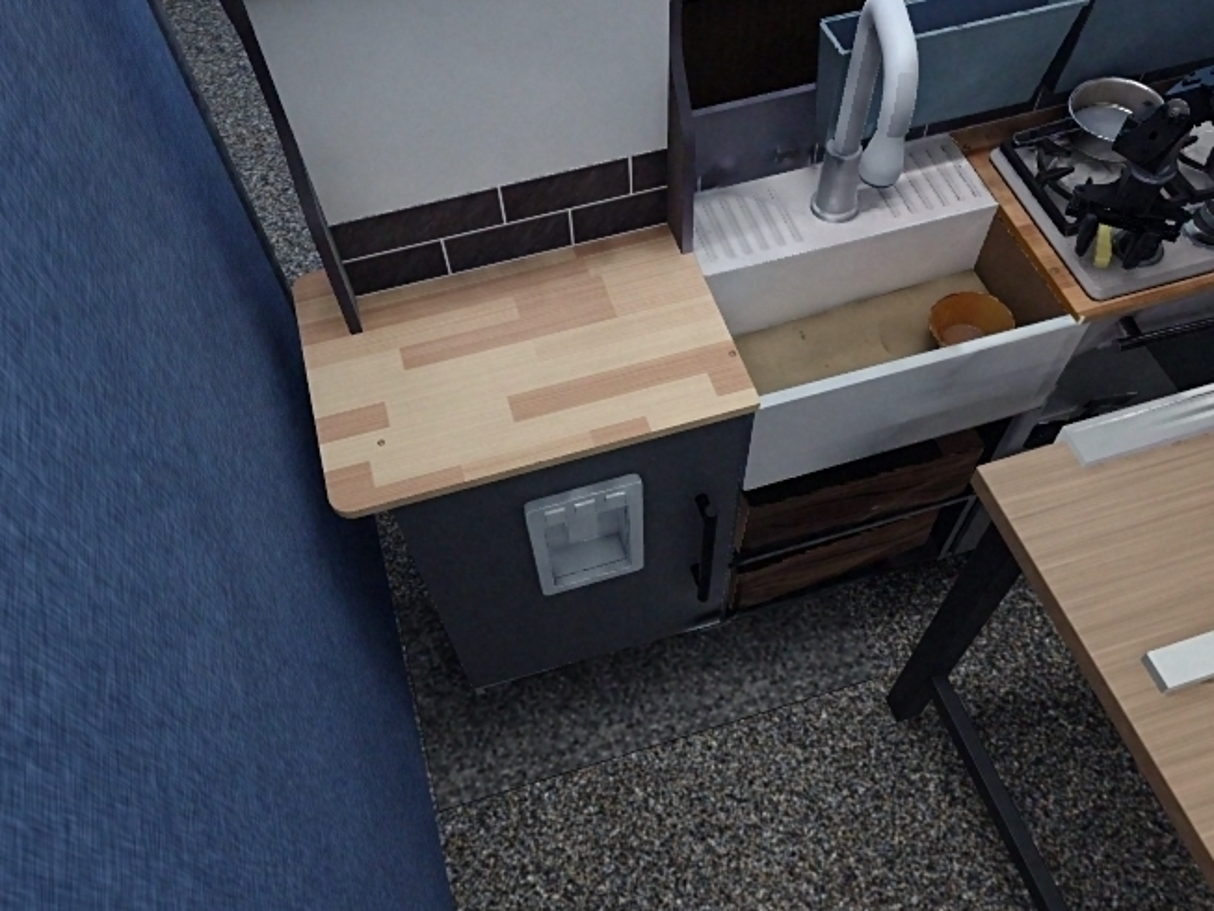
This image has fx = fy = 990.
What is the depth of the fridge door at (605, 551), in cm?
106.9
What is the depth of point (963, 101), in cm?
99.0
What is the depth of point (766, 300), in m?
1.037
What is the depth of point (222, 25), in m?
2.087
